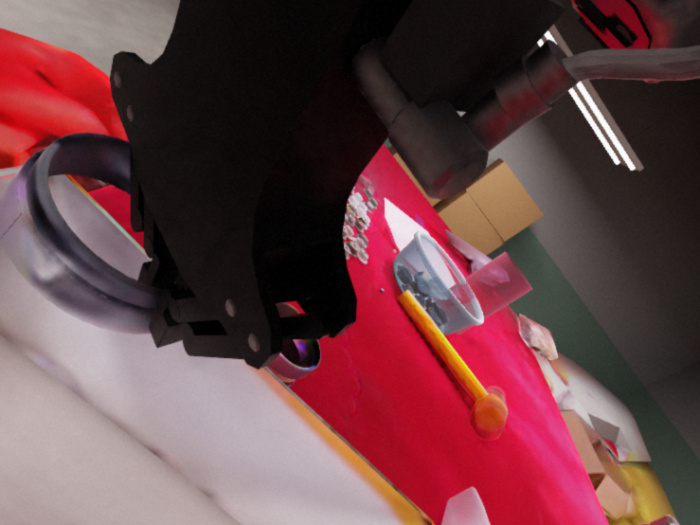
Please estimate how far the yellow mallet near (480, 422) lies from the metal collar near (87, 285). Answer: 28.3 in
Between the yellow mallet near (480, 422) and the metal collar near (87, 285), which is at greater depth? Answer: the yellow mallet
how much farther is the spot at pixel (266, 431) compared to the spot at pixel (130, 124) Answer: 5.6 in
